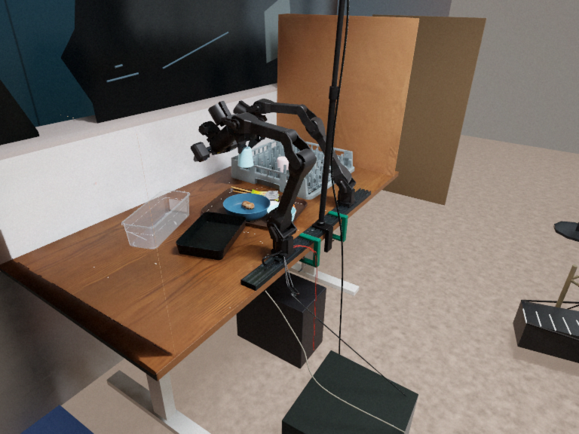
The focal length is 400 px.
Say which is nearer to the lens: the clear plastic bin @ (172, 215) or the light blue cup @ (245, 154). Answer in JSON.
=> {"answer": "clear plastic bin"}
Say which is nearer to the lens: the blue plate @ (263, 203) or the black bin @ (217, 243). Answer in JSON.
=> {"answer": "black bin"}
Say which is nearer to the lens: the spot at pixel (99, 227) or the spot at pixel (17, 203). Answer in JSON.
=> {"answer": "spot at pixel (17, 203)"}
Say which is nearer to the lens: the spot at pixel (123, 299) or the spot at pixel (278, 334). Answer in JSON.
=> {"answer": "spot at pixel (123, 299)"}
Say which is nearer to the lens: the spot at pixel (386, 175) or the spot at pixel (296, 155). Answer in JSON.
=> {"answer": "spot at pixel (296, 155)"}
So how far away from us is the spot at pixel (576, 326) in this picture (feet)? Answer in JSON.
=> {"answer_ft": 6.1}
